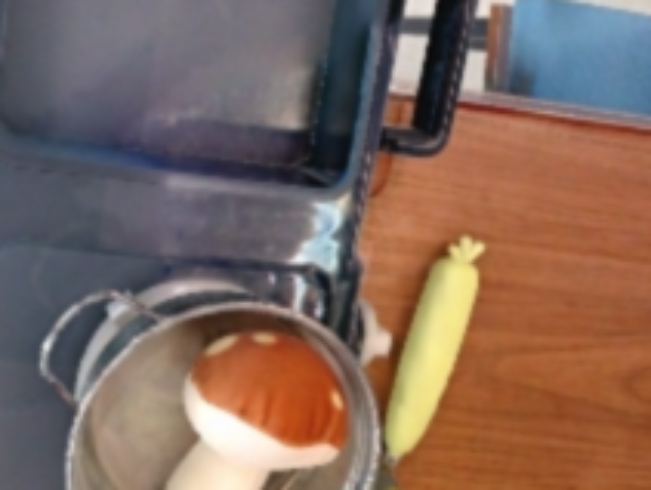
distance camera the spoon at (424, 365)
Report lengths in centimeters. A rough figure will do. 35
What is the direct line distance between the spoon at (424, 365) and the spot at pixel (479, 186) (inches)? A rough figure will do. 3
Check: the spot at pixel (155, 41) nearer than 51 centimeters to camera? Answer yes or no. yes
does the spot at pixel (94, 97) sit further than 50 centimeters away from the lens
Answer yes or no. no
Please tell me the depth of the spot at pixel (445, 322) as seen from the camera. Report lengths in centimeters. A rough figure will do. 35
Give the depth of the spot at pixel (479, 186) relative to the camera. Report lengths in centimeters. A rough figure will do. 36
